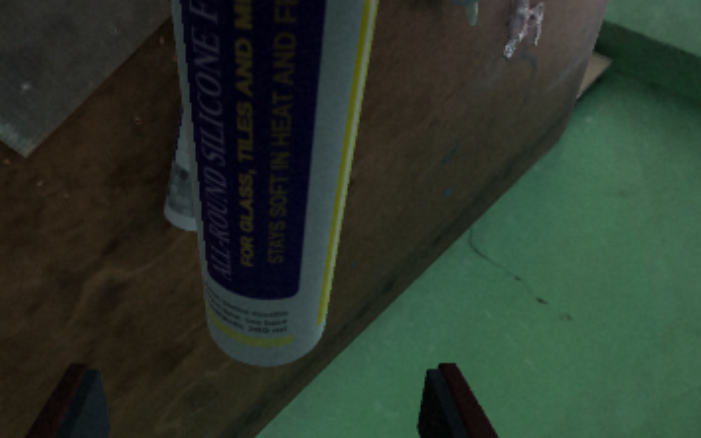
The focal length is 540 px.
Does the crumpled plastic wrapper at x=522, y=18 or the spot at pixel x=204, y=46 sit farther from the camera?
the crumpled plastic wrapper at x=522, y=18
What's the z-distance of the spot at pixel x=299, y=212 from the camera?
approx. 14.3 cm
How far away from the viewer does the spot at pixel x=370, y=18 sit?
approx. 12.0 cm
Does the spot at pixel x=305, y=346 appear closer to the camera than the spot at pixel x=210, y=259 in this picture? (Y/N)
N
